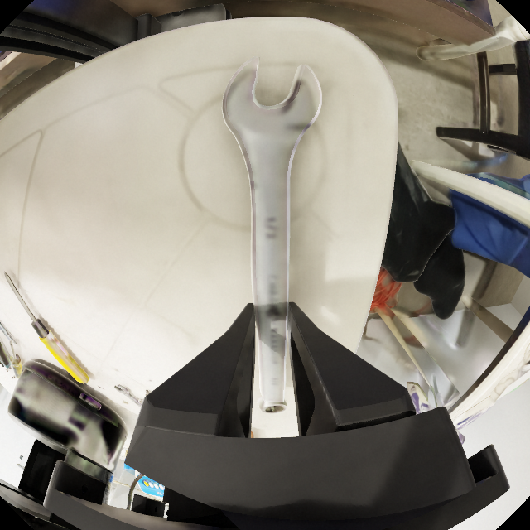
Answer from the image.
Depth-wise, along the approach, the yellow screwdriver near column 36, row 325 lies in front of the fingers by 1.9 cm.
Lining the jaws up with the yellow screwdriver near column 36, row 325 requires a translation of 23.3 cm left and 5.5 cm down.
